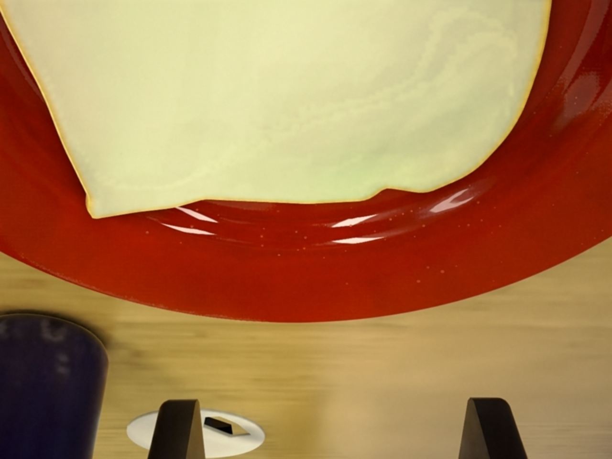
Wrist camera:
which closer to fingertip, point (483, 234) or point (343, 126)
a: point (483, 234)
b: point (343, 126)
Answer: b
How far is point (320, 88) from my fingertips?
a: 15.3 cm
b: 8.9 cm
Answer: b
